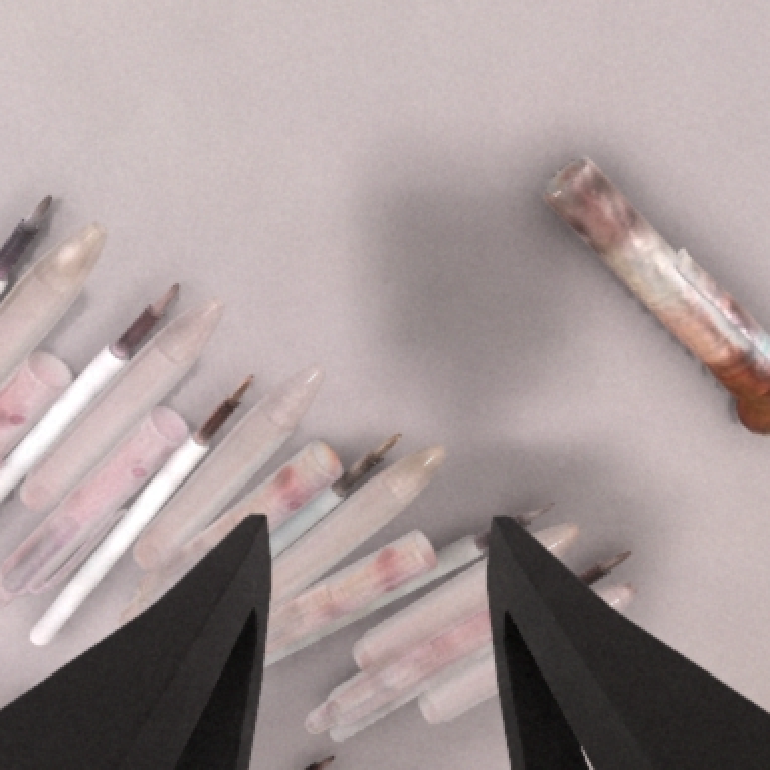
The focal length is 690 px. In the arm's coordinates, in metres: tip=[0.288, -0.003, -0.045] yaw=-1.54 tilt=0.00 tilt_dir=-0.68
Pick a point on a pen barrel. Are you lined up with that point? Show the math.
Pen barrel: pixel (370, 499)
Where the gripper would land: (376, 382)
Offset right in the picture ~ -0.002 m
Offset up in the picture ~ -0.027 m
Picture right, in the arm's axes = (cos(yaw), sin(yaw)) = (cos(-1.54), sin(-1.54)) = (0.031, -1.000)
Picture up, in the arm's axes = (-sin(yaw), cos(yaw)) = (1.000, 0.031)
Move = offset right * picture right + offset up * picture up = -0.002 * (0.031, -1.000) + (-0.027) * (1.000, 0.031) = (-0.027, 0.001) m
Target = tip + move = (0.288, -0.003) + (-0.027, 0.001) = (0.261, -0.002) m
Length of the move = sqrt((-0.027)**2 + 0.001**2) = 0.027 m
Lined up (within 0.02 m)? 0.027 >= 0.02, so no
